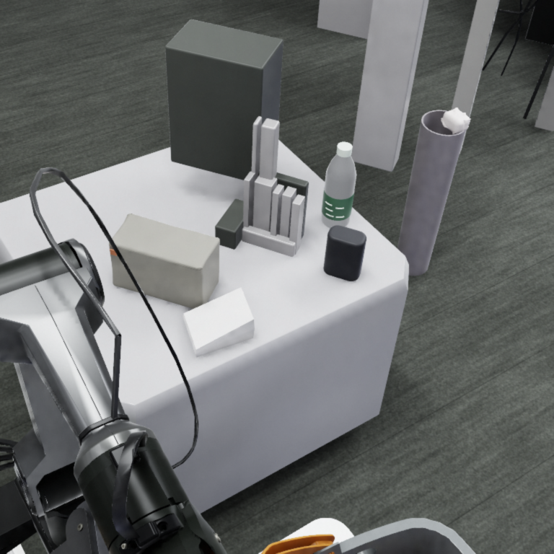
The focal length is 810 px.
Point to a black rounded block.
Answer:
[353,245]

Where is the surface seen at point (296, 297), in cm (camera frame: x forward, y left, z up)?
(155.6, -3.7, -4.0)

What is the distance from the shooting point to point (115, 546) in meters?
0.480

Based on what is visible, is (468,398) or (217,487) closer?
(217,487)

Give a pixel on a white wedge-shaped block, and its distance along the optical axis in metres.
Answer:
(223, 322), 1.451 metres

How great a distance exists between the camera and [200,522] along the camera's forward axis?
1.570ft

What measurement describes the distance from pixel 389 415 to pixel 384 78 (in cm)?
82.8

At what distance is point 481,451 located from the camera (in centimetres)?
195.6

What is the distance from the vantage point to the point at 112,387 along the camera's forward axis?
0.544 m

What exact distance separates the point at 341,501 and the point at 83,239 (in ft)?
2.699

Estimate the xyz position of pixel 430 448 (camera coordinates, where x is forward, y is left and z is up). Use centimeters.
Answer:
(195.5, -37.1, -41.4)

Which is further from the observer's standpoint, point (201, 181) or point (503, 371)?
point (503, 371)

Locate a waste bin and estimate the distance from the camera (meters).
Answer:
(418, 236), 2.266 meters

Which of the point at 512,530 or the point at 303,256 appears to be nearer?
the point at 303,256

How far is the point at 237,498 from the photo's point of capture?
1833 mm

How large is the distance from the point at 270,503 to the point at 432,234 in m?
0.894

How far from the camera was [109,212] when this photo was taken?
5.596ft

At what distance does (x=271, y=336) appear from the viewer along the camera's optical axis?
1.482 meters

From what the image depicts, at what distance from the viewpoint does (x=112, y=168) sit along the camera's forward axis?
1813 millimetres

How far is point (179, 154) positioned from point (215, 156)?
82mm

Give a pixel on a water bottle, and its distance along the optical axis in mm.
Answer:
(343,192), 1630 mm
